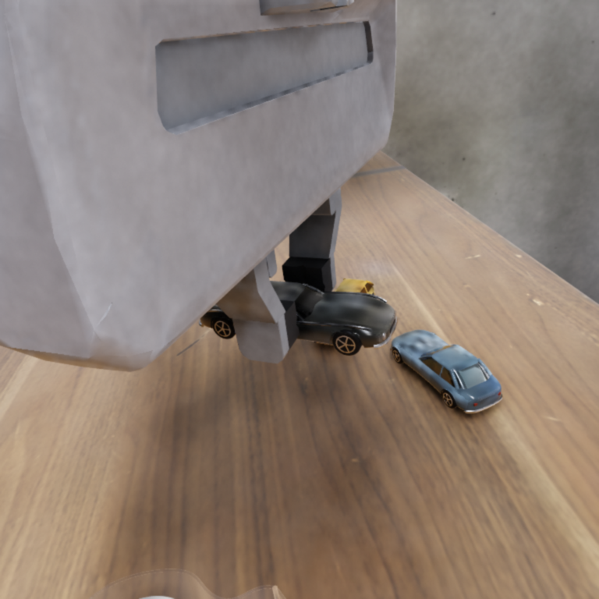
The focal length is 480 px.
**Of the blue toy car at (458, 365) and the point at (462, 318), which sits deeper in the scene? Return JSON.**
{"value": "point at (462, 318)"}

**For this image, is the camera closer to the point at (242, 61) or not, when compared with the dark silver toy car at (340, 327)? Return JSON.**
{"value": true}

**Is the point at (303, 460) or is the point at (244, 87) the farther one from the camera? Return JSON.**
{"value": "point at (303, 460)"}

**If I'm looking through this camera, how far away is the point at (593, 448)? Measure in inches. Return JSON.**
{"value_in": 8.6}

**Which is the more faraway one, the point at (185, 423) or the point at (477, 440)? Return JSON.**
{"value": "point at (185, 423)"}

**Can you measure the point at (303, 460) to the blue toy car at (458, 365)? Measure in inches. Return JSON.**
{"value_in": 3.7}

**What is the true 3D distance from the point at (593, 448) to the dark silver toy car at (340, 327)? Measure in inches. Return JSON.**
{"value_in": 5.6}

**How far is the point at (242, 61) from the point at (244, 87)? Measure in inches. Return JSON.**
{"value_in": 0.2}

